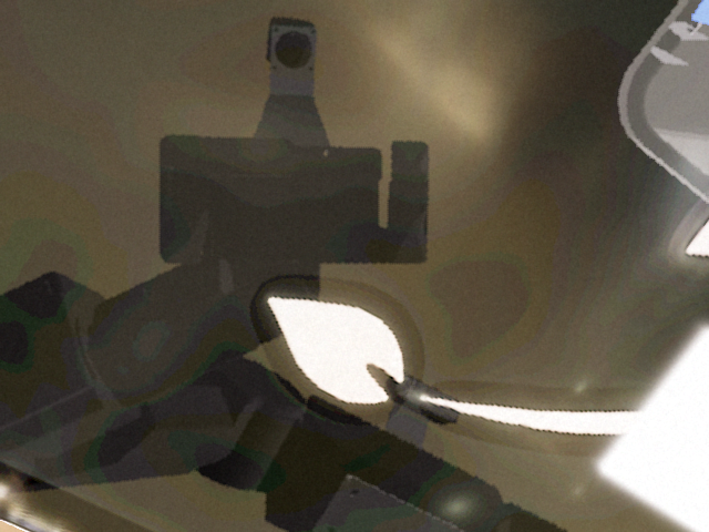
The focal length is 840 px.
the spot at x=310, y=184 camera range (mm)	239
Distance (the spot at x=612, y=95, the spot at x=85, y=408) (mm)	180
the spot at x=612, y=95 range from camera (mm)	239
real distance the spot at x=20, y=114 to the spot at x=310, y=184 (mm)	82
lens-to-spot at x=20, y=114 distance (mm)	229
